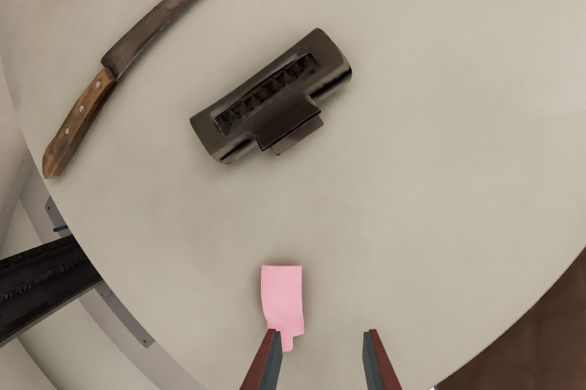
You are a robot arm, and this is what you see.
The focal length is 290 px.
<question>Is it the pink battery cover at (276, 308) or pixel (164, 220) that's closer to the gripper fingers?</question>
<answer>pink battery cover at (276, 308)</answer>
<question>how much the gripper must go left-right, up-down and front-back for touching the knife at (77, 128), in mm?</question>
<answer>left: 203 / up: 140 / forward: 38</answer>
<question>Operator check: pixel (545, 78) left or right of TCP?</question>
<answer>right</answer>
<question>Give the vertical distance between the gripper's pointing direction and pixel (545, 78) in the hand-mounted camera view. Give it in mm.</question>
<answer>up: 185</answer>
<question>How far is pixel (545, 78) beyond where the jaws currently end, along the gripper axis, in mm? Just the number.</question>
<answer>57</answer>
